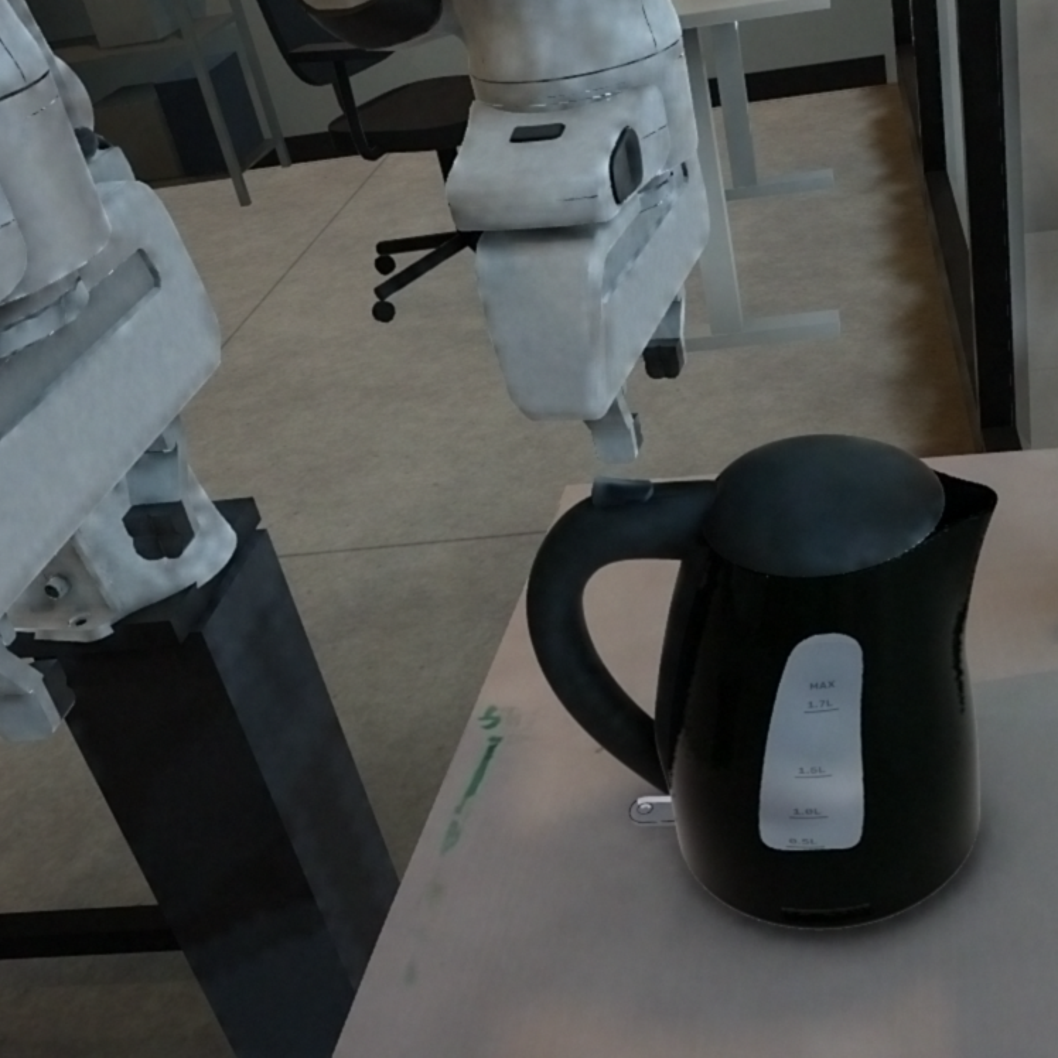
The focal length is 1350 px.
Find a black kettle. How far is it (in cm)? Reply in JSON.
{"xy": [862, 637], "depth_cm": 58.6}
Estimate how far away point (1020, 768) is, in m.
0.745
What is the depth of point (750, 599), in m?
0.592
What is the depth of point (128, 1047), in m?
1.607
